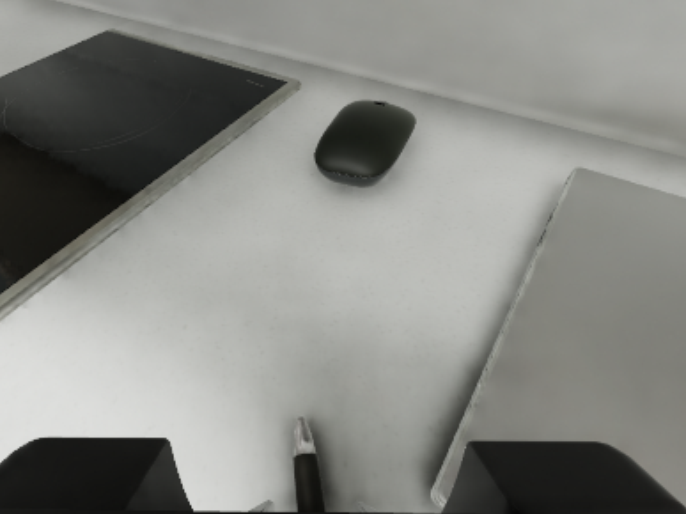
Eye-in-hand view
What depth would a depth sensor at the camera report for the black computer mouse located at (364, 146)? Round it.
26 cm from the camera.
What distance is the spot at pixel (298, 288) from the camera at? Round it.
21 cm or so.
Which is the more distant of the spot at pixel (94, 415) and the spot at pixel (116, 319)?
It's the spot at pixel (116, 319).
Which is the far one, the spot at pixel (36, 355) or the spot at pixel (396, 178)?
I think the spot at pixel (396, 178).
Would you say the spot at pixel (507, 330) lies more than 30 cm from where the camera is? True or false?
False
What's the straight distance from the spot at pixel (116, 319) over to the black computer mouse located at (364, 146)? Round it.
Around 19 cm.
